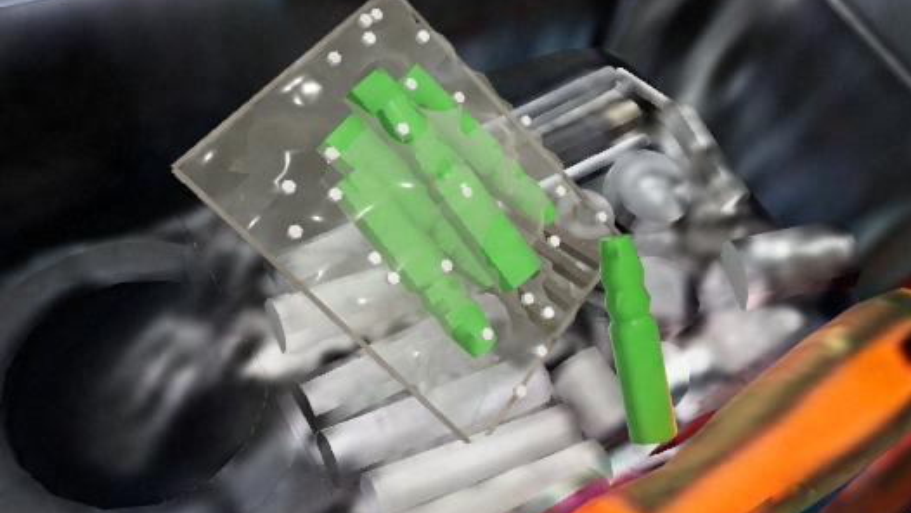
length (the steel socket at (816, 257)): 2.1 centimeters
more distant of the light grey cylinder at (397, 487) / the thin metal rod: The thin metal rod
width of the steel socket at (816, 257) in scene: 1.1 centimeters
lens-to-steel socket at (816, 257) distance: 13.3 centimeters
